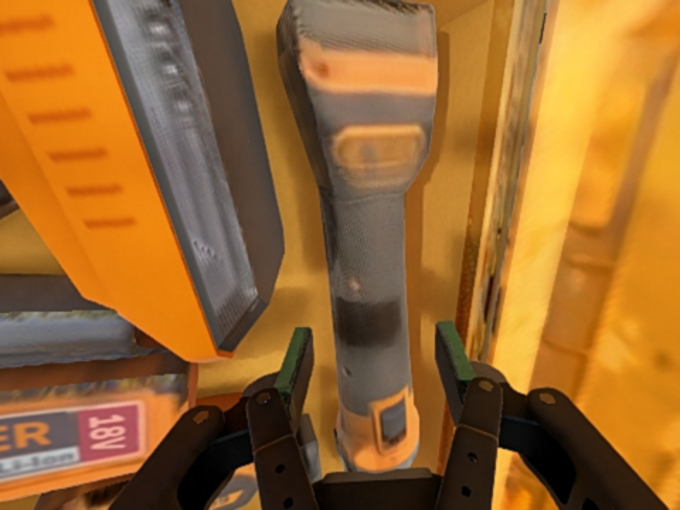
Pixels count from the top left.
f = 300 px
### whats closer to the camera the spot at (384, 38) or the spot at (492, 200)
spot at (384, 38)

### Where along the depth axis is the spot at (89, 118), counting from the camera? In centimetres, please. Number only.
8.7

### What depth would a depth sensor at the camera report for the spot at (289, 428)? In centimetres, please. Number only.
9.6

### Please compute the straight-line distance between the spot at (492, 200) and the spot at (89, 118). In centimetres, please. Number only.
15.7

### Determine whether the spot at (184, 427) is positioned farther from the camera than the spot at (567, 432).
yes

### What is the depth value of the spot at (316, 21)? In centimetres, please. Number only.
11.5

